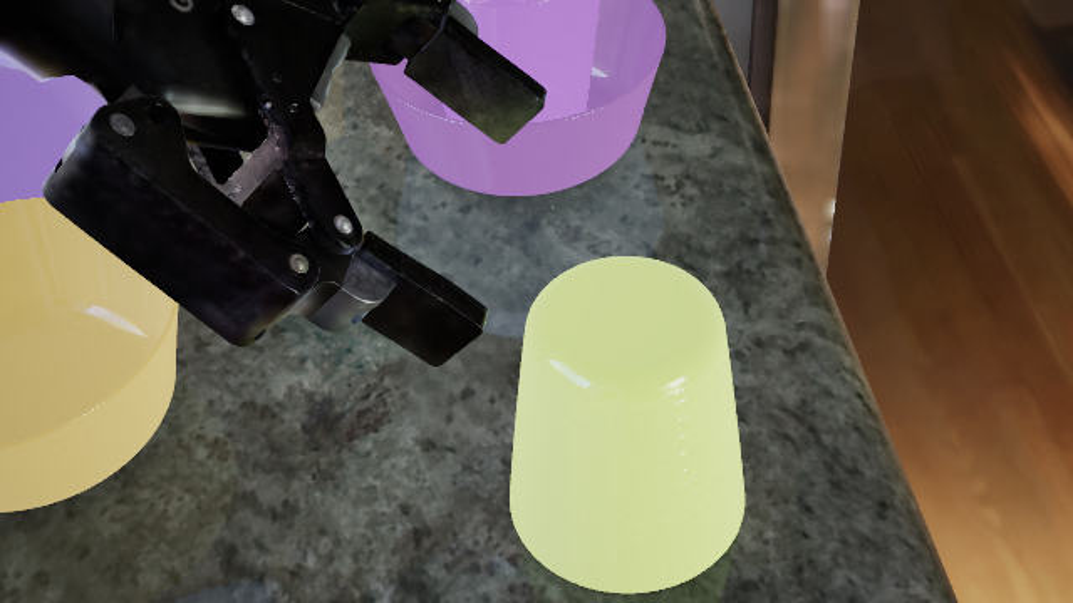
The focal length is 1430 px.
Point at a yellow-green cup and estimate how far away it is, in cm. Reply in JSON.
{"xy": [632, 510], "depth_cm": 41.6}
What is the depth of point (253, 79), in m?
0.333
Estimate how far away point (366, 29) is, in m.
0.394
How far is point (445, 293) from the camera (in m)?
0.346
